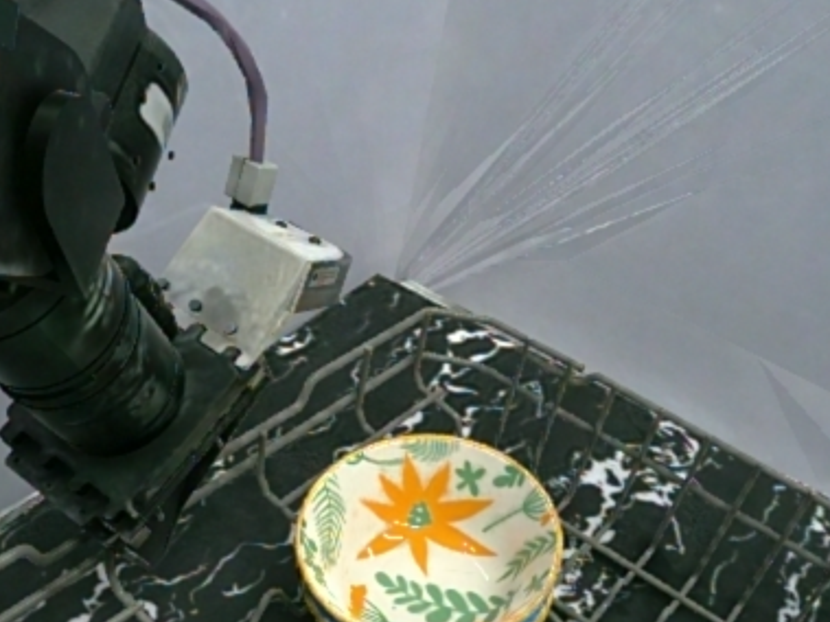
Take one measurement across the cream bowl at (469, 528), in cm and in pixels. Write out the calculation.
Real span ≈ 12.2 cm
Opposite edges: (313, 485), (543, 600)
Span in the image = √((543 − 313)² + (600 − 485)²) = 257 px
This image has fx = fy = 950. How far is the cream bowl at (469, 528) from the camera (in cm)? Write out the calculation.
Depth = focal length × real span ÷ span in the image = 950 × 12.2 ÷ 257 = 45.1 cm
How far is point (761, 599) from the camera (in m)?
0.56
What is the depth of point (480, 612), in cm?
45.8
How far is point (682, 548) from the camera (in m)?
0.58
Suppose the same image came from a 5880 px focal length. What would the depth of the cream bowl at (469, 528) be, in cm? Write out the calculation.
Depth = focal length × real span ÷ span in the image = 5880 × 12.2 ÷ 257 = 279.1 cm
